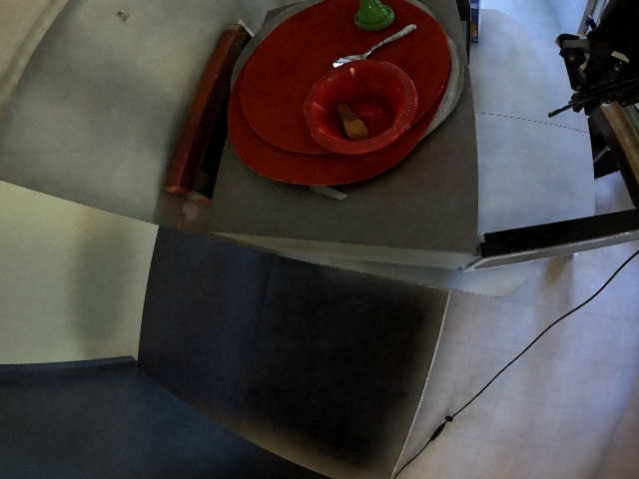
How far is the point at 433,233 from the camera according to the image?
35.5 cm

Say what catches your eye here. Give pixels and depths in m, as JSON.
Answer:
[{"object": "red place mat", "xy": [289, 162], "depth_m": 0.427}, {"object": "red bowl", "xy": [370, 81], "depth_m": 0.370}, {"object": "grey woven placemat", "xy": [455, 59], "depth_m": 0.369}]

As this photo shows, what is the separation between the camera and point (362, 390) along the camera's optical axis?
4.325ft

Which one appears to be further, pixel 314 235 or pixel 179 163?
pixel 179 163

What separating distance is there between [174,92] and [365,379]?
4.522 ft

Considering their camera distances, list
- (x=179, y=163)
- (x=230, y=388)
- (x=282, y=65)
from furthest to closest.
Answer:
(x=230, y=388)
(x=179, y=163)
(x=282, y=65)

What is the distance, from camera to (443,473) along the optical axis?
1076mm

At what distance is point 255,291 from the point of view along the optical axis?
1628 mm

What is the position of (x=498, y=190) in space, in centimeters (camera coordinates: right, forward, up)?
(41.5, 59.8, 11.4)

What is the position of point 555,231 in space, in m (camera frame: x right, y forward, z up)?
(0.302, 0.297, 0.011)

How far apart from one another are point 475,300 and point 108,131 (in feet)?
4.64

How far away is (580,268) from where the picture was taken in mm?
1018

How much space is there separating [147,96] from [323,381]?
141.5 cm

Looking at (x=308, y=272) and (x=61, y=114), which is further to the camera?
(x=308, y=272)

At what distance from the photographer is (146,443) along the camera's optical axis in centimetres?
112.9

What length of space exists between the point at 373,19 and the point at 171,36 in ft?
1.29

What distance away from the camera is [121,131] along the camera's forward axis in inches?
16.50

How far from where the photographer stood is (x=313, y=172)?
409mm
